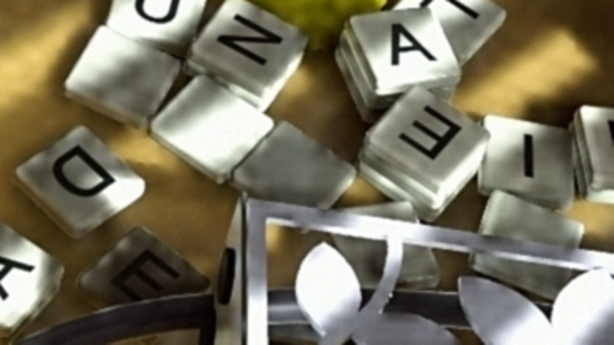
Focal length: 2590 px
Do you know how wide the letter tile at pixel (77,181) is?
1.9 centimetres
